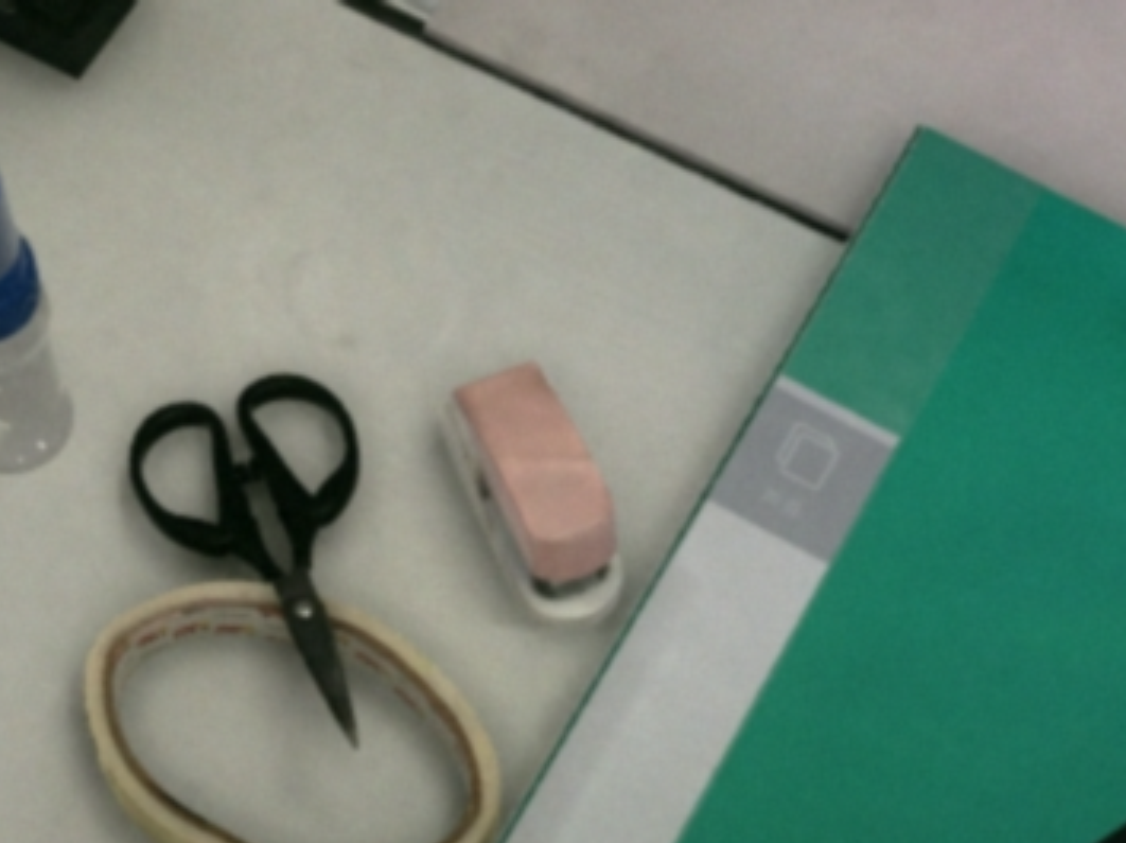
Give the true size of the pink stapler along its longest axis. Write numbers in words.
Seven centimetres

What's the distance from my viewpoint to the clear bottle located at <1, 408>? Write numbers in words.
Eighty-one centimetres

Depth of the black scissors from the viewer? Write numbers in words.
Seventy-nine centimetres

